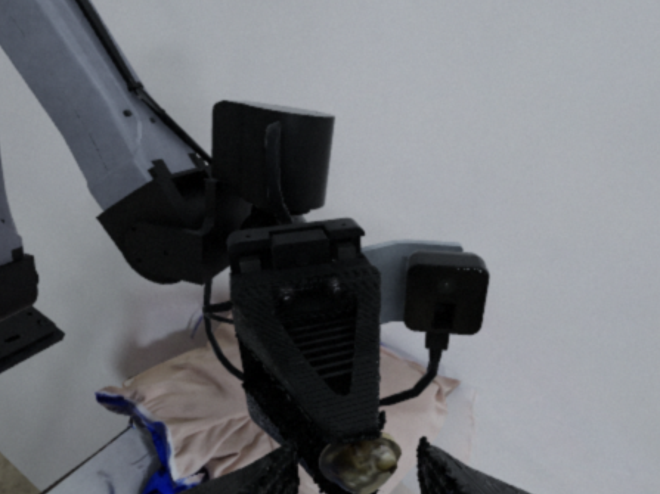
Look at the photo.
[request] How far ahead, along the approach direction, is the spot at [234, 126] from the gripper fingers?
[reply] Roughly 0.119 meters ahead of the tips.
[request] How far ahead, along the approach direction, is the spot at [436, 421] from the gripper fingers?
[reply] Roughly 0.342 meters ahead of the tips.
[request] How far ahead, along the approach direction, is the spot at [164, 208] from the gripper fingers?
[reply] Roughly 0.126 meters ahead of the tips.
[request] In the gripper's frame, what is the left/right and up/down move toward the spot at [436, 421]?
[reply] It's 0.089 meters right and 0.173 meters down in the gripper's frame.
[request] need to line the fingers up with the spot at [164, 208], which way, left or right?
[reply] For the spot at [164, 208], it's left.
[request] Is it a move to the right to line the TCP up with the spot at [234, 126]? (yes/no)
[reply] no
